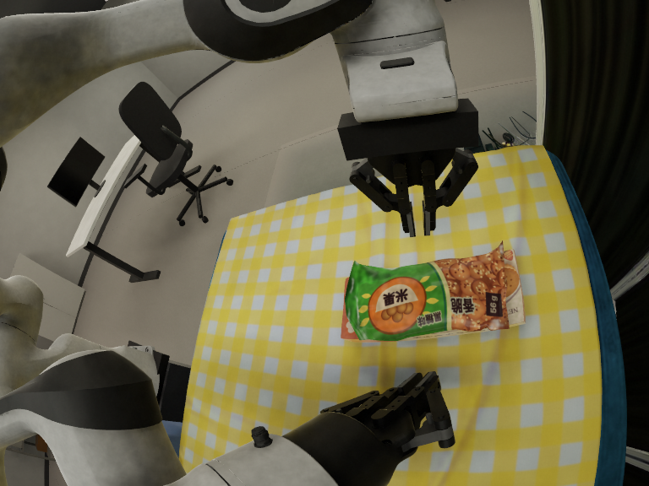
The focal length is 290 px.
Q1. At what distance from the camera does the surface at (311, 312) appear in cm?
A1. 45.2 cm

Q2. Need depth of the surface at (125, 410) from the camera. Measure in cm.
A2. 13.1 cm

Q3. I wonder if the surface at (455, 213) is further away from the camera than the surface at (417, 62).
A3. Yes

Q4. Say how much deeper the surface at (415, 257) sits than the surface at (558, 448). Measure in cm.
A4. 21.4 cm

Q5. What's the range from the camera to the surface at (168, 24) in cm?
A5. 18.4 cm

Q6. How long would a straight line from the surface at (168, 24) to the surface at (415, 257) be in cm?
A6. 41.3 cm

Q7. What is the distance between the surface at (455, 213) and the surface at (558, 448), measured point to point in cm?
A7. 35.6 cm

